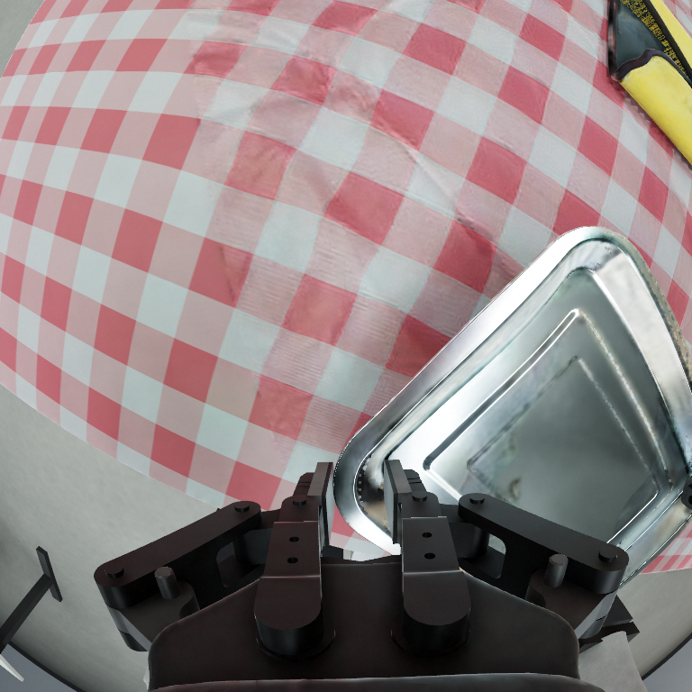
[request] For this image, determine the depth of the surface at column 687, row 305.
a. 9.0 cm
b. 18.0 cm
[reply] b. 18.0 cm
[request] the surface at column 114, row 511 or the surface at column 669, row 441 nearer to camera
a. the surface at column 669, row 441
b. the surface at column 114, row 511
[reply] a. the surface at column 669, row 441
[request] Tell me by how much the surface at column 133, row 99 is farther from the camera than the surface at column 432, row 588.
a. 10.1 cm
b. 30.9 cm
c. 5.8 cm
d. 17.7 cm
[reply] a. 10.1 cm
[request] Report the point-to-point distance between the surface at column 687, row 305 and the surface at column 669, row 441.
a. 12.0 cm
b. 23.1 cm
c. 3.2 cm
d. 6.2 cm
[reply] a. 12.0 cm
